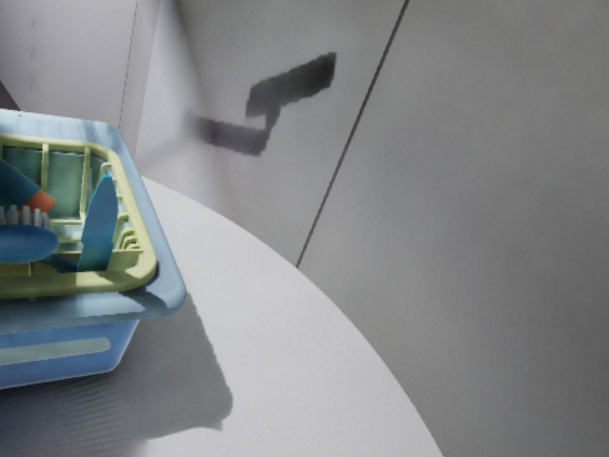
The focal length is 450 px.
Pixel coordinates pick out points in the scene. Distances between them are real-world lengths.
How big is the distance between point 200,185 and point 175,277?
1.138 metres

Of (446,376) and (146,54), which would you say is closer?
(446,376)

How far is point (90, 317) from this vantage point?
25.0 centimetres

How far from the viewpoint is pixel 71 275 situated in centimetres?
25.5

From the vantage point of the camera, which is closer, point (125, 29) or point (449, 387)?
point (449, 387)

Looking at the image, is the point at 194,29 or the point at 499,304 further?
the point at 194,29

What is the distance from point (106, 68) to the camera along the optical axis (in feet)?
6.283

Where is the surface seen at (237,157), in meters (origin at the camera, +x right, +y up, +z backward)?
(-0.180, 0.190, -1.213)

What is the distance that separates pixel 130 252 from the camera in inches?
11.36

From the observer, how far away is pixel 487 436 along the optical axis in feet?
2.280

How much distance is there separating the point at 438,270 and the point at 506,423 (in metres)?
0.246

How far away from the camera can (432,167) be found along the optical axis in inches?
29.26

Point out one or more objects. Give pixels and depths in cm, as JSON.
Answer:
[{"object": "blue flat utensil", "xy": [104, 212], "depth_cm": 24.0}, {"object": "yellow green dish rack", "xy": [121, 272], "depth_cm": 26.9}]

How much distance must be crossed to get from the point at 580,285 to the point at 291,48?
2.455 feet

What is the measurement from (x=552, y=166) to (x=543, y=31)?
0.179 metres

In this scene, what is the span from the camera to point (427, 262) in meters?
0.762

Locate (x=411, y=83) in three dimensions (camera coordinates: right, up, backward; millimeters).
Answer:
(182, 247, -766)

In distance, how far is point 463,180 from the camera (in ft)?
2.299
